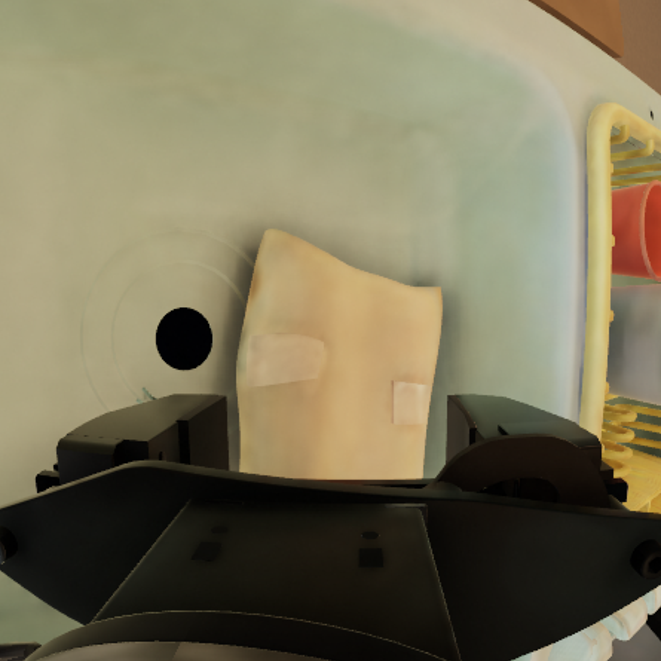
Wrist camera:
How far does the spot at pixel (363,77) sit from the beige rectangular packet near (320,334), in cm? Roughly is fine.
8 centimetres
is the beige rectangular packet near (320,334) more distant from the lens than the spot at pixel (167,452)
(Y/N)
Y
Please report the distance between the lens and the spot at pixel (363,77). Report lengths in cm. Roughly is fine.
15 centimetres
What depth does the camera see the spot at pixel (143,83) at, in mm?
140 millimetres
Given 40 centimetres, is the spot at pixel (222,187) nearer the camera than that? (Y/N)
Y
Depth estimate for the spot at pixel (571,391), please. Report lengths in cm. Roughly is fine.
17 centimetres
